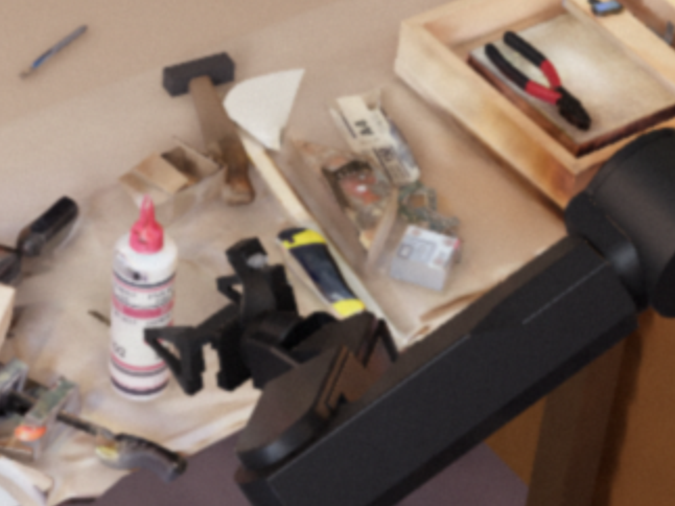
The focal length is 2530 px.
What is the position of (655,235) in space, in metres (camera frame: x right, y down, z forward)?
(0.251, -0.014, 2.007)

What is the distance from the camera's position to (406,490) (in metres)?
1.991

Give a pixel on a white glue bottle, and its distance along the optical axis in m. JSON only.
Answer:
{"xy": [138, 304], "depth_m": 2.400}

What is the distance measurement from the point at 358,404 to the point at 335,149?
2.650ft

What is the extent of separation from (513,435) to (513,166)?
960 mm

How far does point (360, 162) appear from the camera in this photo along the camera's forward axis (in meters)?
2.727

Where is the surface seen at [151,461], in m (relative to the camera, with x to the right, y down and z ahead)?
(-0.175, 0.196, 2.378)

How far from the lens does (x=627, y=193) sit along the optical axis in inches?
79.82

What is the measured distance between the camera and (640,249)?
79.42 inches

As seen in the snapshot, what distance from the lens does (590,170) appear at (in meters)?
2.721

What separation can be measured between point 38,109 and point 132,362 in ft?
1.586

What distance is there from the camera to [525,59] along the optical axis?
2.896 metres

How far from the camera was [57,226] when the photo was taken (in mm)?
2633

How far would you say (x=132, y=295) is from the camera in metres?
2.395
